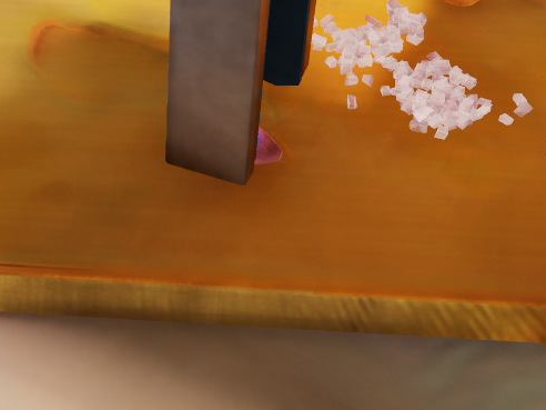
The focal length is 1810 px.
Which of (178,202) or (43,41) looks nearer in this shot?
(178,202)

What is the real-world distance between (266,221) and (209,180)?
0.060ft

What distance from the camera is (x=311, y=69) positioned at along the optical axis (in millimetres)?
453

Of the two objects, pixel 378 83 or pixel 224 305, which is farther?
pixel 378 83

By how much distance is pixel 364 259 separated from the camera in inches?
16.15

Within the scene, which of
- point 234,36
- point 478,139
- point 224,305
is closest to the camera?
point 234,36

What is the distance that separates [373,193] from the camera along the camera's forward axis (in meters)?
0.424

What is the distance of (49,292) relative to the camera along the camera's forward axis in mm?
405

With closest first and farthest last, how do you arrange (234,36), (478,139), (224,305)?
(234,36) → (224,305) → (478,139)

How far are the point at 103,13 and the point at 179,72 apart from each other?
3.29 inches

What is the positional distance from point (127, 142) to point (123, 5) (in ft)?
0.164

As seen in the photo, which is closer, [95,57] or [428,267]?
[428,267]

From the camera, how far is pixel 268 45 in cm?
42.1

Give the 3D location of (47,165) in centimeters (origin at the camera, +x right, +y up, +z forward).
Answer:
(-5.3, 0.9, 42.4)

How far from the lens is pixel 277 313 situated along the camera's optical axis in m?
0.408

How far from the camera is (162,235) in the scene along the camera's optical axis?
0.411 m

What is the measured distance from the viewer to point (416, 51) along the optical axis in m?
0.460

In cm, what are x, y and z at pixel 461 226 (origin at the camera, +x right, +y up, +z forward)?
(4.3, -0.5, 41.9)

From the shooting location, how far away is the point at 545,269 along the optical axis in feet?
1.351

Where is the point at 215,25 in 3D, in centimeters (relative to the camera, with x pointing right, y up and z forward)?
(-1.2, 3.7, 37.1)

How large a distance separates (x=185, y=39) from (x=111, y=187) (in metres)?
0.056

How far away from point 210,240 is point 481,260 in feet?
0.202
